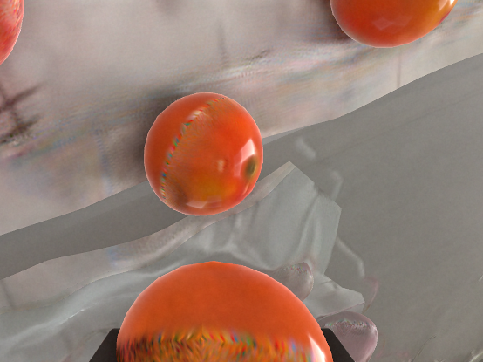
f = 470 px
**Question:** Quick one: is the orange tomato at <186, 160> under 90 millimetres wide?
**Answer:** yes

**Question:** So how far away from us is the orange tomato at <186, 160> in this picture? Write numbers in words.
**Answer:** one hundred fifty-nine millimetres

